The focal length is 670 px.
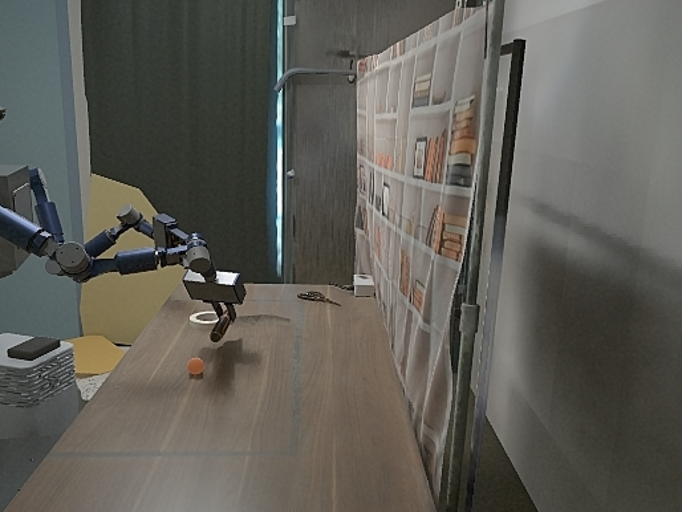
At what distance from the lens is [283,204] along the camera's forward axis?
367.5 cm

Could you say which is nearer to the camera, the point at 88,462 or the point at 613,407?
the point at 88,462

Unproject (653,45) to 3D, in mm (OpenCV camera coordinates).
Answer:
(842, -567, 1779)

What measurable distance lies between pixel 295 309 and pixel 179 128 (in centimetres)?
167.4

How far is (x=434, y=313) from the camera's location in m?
1.383

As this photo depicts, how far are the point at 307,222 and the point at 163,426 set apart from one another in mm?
2367

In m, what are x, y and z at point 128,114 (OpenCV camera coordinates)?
(-1.108, -0.736, 3.502)

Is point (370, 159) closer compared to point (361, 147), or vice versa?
point (370, 159)

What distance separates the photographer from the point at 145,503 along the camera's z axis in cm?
117.0

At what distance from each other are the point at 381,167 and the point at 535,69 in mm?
1067

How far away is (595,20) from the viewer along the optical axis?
2156 millimetres

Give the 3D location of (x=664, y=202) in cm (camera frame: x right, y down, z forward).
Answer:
(83.9, -14.0, 171.1)

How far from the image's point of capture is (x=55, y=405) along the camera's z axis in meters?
2.546

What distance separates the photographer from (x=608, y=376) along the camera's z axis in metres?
2.015

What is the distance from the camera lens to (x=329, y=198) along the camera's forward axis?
3.709 meters

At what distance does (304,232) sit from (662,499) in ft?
7.952

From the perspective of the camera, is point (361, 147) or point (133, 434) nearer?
point (133, 434)

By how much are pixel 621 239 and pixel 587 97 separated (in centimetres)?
54.9

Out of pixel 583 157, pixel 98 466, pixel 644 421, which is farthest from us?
pixel 583 157

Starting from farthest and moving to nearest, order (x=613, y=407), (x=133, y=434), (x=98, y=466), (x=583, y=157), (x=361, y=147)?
(x=361, y=147), (x=583, y=157), (x=613, y=407), (x=133, y=434), (x=98, y=466)

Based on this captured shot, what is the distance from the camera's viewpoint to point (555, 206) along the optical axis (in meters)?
2.483

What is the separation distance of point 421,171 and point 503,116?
1808mm

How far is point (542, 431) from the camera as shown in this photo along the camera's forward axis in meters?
2.585
